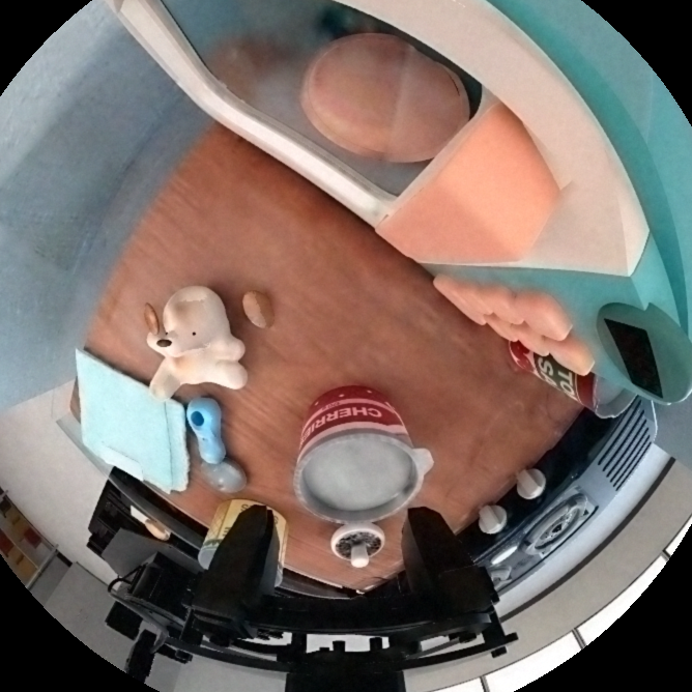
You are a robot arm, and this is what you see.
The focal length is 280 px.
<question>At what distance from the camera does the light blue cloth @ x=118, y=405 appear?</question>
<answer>16.3 cm</answer>
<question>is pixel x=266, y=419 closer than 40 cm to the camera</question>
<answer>yes</answer>
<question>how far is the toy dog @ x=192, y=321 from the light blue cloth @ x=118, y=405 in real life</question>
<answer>12.0 cm</answer>
